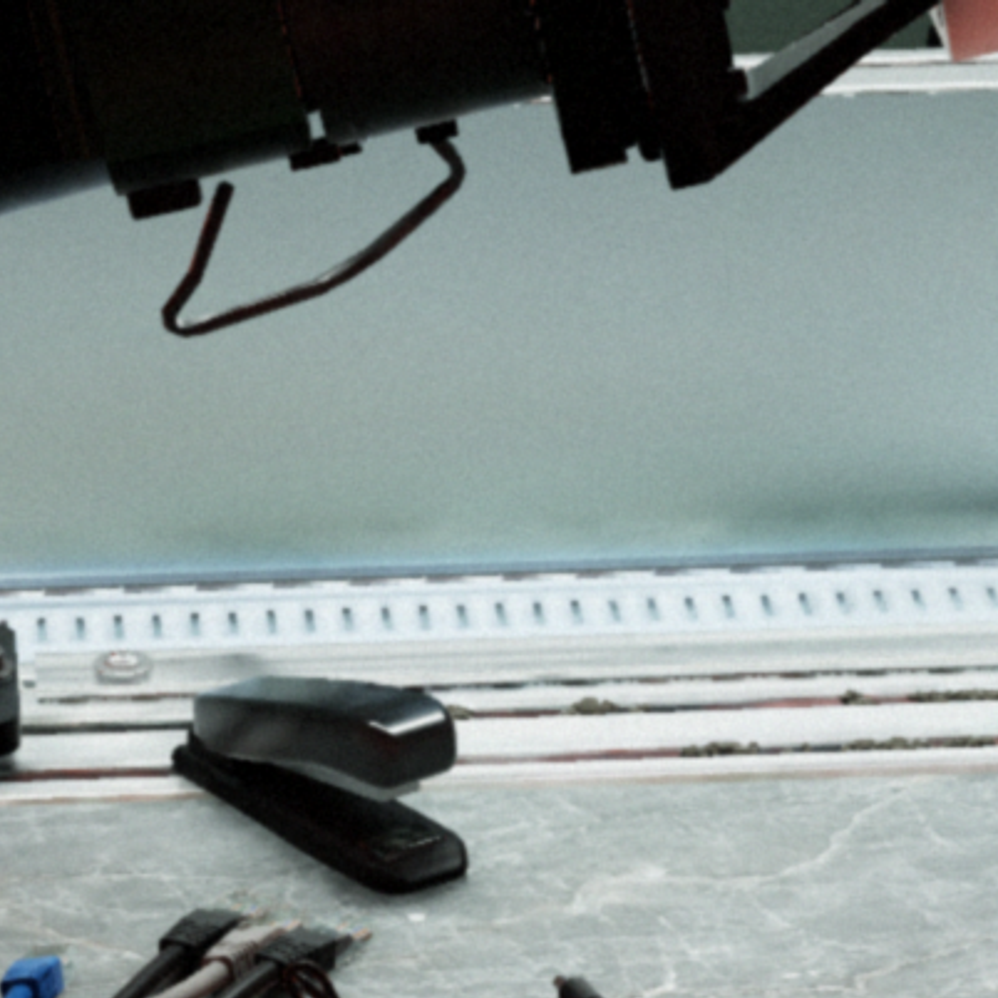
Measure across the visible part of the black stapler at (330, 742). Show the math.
Actual size ≈ 4.8 cm
Opposite edges: (312, 856), (341, 680)
Size in pixels = √((341 − 312)² + (856 − 680)²) = 178 px
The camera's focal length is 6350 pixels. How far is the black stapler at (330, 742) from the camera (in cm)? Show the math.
Depth = focal length × actual size / size in pixels = 6350 × 4.8 / 178 = 171.2 cm
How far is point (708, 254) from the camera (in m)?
2.083
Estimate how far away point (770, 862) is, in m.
1.679
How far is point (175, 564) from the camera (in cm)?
185.4
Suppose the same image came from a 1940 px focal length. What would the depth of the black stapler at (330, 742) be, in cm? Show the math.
Depth = focal length × actual size / size in pixels = 1940 × 4.8 / 178 = 52.3 cm
